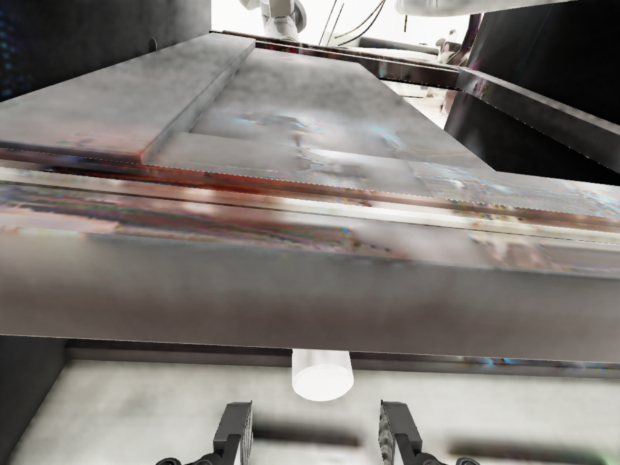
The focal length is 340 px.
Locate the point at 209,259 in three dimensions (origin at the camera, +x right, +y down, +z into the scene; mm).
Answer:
(-18, 5, 61)

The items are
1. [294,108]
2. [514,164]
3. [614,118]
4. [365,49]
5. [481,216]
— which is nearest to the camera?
[481,216]

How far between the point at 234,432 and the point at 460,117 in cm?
47.7

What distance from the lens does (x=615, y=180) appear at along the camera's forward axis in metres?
0.24

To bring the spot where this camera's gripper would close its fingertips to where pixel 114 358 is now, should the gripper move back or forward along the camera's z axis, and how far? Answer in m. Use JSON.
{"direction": "forward", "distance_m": 0.041}

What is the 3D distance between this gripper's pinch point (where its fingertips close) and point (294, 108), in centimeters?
14.3

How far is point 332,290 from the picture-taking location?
6.7 cm

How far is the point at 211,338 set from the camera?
7.3 cm

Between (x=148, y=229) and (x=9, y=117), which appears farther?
(x=9, y=117)

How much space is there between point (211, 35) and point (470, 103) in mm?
327

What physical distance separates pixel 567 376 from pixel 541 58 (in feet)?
0.96

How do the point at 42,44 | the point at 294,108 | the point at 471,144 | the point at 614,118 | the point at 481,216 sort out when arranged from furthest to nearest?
1. the point at 471,144
2. the point at 614,118
3. the point at 294,108
4. the point at 42,44
5. the point at 481,216

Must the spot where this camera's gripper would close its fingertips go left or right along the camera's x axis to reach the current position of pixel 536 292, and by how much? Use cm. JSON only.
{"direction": "right", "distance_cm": 4.6}

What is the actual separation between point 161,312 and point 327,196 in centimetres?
4.4

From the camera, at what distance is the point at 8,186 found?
0.217ft

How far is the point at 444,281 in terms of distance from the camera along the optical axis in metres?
0.07

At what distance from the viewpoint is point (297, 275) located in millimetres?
65

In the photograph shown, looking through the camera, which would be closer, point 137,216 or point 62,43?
point 137,216

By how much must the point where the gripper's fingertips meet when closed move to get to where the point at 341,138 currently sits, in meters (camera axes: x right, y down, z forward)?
(0.011, -0.107, 0.022)

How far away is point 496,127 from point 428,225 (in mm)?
374

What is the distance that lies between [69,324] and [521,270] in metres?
0.09

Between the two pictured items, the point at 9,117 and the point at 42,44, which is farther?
the point at 42,44

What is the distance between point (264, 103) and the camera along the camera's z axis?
17.5 cm

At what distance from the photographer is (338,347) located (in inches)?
3.05

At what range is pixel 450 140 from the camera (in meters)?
0.17

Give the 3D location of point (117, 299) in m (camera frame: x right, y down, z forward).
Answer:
(-0.038, 0.013, 0.066)

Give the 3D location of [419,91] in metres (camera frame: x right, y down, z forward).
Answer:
(0.250, -0.323, 0.769)
